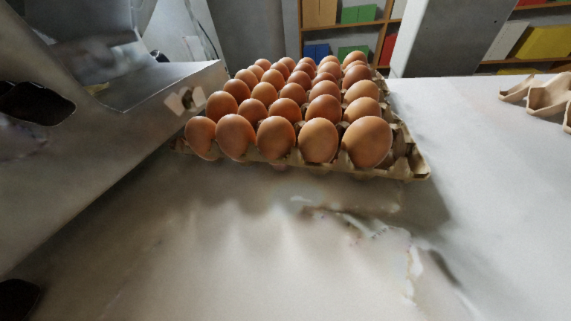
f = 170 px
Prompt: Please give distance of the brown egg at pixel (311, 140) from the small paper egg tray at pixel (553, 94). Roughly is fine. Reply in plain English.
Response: My estimate is 14in.

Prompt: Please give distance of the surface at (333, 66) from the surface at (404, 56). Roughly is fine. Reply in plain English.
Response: My estimate is 14in.

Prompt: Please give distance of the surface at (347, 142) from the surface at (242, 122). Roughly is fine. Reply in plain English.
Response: My estimate is 4in.

